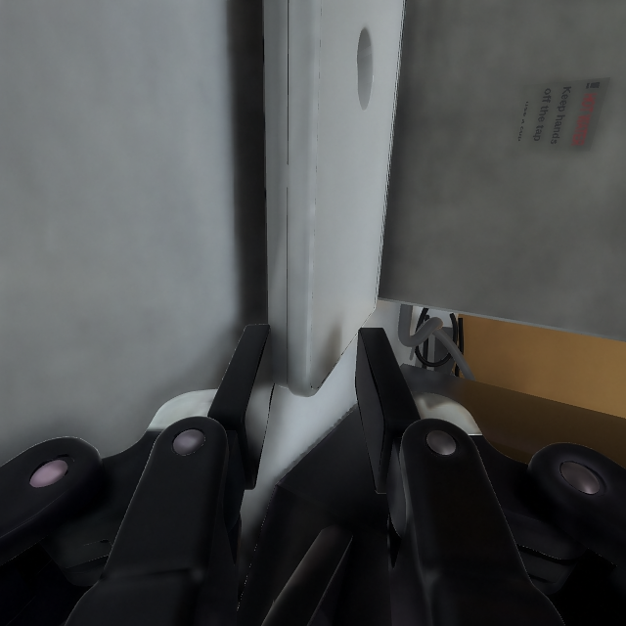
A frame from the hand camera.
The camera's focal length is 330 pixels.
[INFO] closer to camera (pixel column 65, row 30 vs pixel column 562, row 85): pixel column 65, row 30
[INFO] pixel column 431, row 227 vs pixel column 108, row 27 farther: pixel column 431, row 227
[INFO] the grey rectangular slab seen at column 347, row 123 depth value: 0.09 metres
